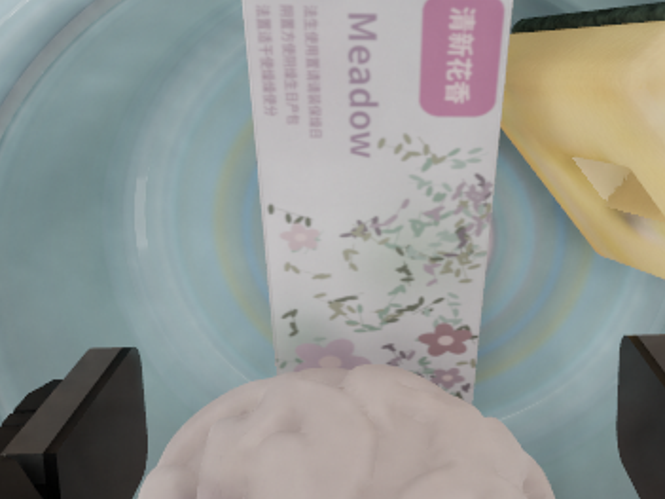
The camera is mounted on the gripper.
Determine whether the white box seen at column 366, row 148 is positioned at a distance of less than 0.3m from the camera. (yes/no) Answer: yes
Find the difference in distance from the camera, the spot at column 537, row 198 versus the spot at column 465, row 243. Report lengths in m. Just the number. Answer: 0.043
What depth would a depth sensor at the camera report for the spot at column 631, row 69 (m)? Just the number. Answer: 0.152
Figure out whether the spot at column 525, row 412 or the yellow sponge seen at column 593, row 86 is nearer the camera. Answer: yellow sponge seen at column 593, row 86
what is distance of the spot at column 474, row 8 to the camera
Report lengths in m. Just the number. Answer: 0.170
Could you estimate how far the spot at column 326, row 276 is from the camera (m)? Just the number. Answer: 0.216
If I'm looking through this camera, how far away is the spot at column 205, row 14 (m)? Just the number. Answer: 0.223
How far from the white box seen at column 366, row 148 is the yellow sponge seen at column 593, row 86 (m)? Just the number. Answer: 0.051
